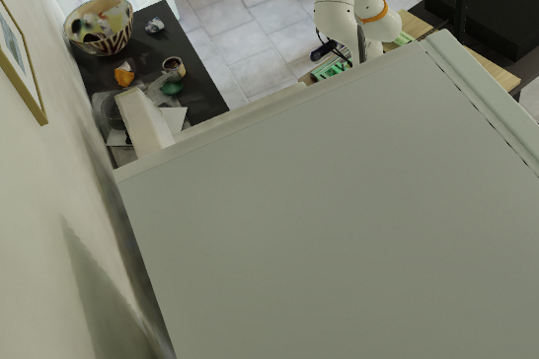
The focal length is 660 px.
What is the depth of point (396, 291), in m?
1.044
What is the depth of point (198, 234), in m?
1.170
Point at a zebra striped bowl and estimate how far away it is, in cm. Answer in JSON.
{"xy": [120, 12], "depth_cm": 300.2}
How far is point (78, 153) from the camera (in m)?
1.867
